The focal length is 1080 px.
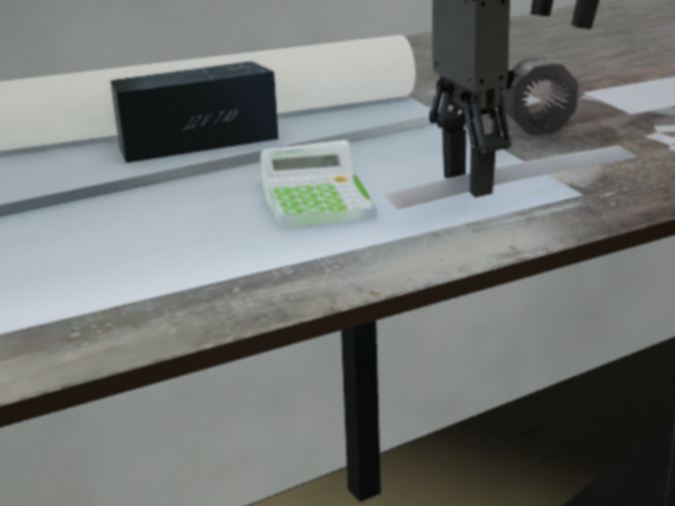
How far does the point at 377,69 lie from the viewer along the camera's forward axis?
1560 millimetres

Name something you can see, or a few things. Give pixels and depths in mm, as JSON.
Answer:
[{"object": "grey octagonal block", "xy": [562, 97], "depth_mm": 1449}, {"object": "long light grey strip", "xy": [620, 155], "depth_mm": 1273}, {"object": "black battery", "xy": [214, 98], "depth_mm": 1418}, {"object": "wide white strip", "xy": [670, 91], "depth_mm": 1596}, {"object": "long steel ruler", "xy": [165, 175], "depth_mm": 1358}]

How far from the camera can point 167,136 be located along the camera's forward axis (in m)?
1.416

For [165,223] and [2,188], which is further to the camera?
[2,188]

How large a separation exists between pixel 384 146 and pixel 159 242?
37.8 centimetres

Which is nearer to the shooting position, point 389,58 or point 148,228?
point 148,228

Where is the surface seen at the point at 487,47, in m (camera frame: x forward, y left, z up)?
(1.085, -0.152, 0.207)

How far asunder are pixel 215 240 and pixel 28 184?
31.1 cm

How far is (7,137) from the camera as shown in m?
1.431

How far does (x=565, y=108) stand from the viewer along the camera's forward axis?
4.786 ft

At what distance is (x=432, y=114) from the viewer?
1.203 meters

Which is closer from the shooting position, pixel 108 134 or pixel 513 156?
pixel 513 156

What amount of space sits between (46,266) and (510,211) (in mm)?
513

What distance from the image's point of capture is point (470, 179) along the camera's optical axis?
3.823 ft

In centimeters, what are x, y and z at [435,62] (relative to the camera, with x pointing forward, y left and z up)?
(116.3, -10.6, 20.6)

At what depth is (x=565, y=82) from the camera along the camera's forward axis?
4.729 ft

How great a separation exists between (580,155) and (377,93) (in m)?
0.403

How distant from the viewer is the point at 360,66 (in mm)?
1552
